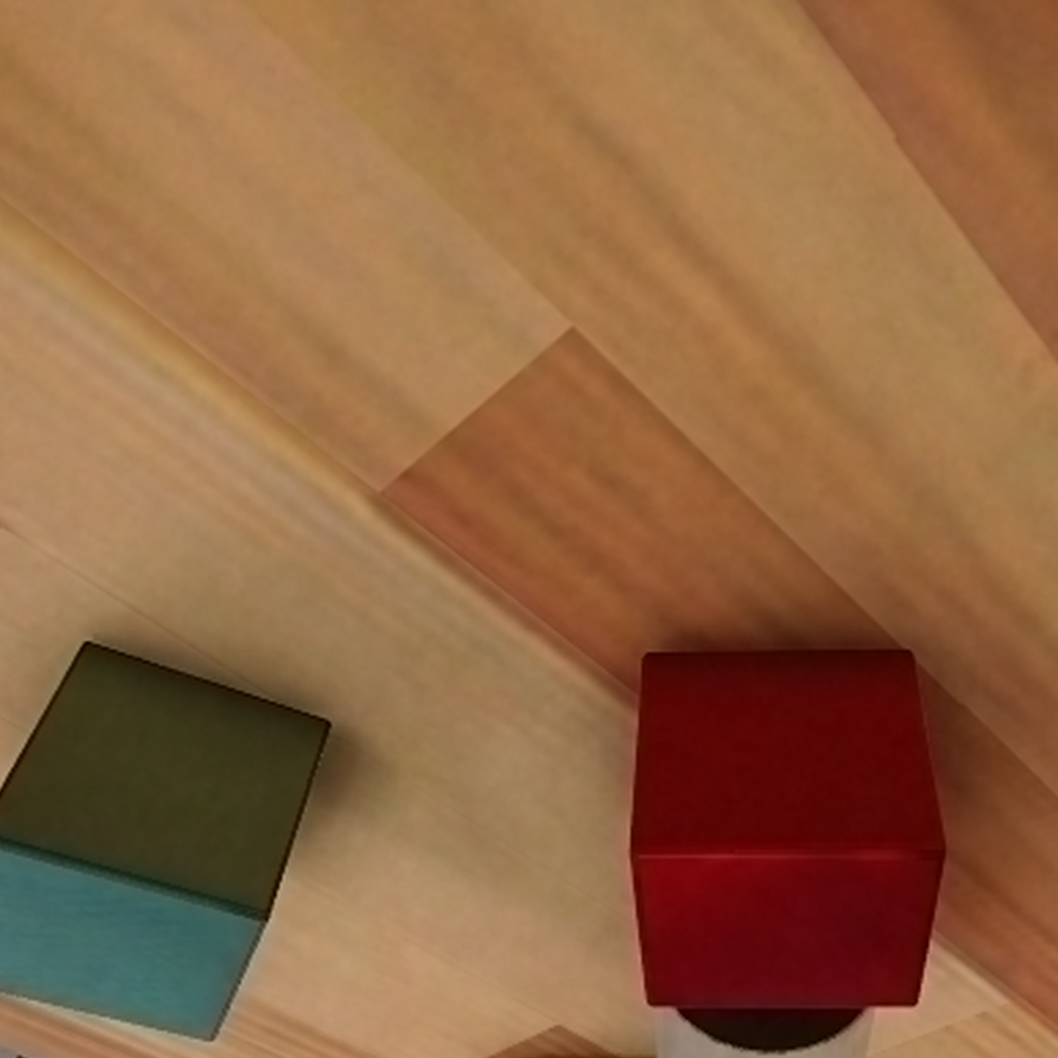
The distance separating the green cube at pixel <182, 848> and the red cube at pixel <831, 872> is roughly 6.7 cm.
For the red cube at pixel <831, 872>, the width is 3.0 cm.
